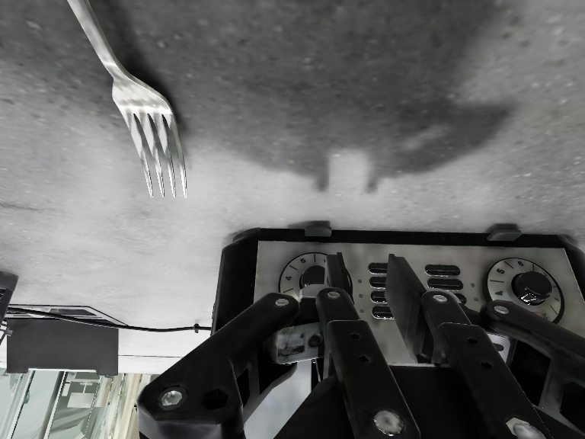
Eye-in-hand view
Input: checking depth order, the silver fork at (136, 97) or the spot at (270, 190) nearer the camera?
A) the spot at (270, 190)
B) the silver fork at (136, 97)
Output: B
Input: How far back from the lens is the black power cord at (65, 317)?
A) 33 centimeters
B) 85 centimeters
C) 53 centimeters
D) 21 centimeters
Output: C
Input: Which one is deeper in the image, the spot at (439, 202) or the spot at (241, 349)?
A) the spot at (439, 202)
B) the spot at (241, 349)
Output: A
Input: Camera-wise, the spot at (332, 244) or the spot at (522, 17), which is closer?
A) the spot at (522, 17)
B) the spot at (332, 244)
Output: A
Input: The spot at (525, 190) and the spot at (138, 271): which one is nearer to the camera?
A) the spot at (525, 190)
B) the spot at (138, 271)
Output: A
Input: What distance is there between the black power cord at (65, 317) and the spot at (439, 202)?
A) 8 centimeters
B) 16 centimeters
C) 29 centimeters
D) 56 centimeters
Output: D
